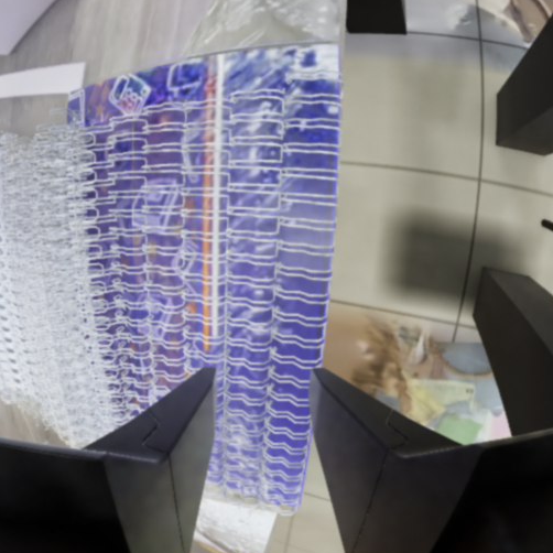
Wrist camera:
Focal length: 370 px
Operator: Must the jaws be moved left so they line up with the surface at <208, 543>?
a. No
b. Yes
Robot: b
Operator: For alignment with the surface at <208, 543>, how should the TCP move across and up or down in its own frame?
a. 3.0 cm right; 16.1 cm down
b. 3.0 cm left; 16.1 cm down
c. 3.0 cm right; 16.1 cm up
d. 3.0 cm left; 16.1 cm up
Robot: b
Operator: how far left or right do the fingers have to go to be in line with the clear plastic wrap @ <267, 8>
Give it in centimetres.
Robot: 0.3 cm right.
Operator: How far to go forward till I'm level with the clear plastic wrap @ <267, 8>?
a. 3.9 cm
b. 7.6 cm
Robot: a
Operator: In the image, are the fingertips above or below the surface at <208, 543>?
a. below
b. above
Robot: b
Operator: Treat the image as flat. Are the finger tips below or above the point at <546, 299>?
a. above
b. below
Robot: b
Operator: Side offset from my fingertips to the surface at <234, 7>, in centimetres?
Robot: 1.0 cm left.
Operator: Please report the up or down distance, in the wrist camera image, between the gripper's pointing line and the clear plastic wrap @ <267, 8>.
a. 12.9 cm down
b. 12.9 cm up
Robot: b
